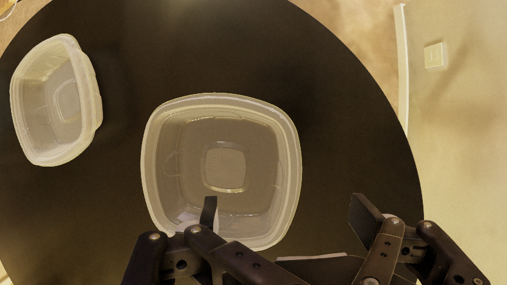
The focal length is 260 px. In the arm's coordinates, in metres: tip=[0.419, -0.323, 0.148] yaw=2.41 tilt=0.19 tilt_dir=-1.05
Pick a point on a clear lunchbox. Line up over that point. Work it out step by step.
Clear lunchbox: at (37, 104)
Spot straight below the gripper: (283, 162)
Error right in the picture ≈ -0.383 m
Error up in the picture ≈ 0.089 m
Picture right, in the arm's axes = (cos(yaw), sin(yaw)) = (cos(2.41), sin(2.41)) = (-0.744, 0.668)
Picture up, in the arm's axes = (-sin(yaw), cos(yaw)) = (-0.668, -0.744)
Move = error right × picture right + error up × picture up = -0.383 × (-0.744, 0.668) + 0.089 × (-0.668, -0.744) = (0.225, -0.322) m
New position = tip + move = (0.419, -0.323) + (0.225, -0.322) = (0.644, -0.645) m
Length of the move = √(0.225² + (-0.322)²) = 0.393 m
Lined up to begin with (within 0.02 m)? 0.393 ≥ 0.02, so no
